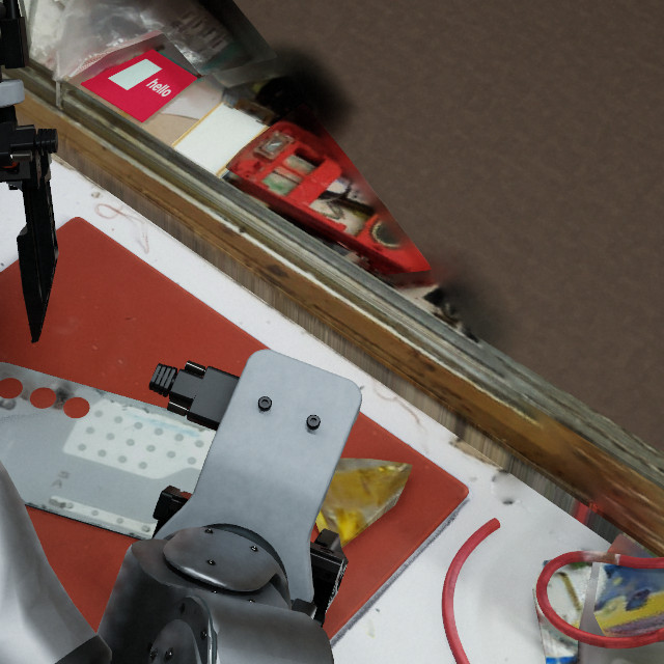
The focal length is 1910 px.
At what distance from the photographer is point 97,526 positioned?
0.881 metres

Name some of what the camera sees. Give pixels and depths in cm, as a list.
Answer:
- looped red cable (612, 558): 86.4 cm

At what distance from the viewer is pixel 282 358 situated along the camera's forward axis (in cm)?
74.3

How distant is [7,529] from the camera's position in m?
0.495

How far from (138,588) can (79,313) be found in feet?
1.101

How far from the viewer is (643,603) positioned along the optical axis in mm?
855

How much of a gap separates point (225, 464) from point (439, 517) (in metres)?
0.195

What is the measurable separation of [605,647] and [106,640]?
0.266 m

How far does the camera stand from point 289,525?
0.725 metres

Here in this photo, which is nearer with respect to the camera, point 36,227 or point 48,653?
point 48,653

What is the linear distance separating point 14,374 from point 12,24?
0.183 metres

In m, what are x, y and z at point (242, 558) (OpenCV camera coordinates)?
(-0.032, 0.080, 0.671)

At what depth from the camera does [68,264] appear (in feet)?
3.212

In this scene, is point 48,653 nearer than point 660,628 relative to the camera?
Yes

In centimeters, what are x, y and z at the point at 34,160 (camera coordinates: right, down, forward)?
(-13.1, -7.6, 84.2)

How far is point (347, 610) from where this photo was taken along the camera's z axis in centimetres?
86.2

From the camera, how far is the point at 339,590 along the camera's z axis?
86.8 centimetres

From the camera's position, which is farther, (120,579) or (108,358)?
(108,358)
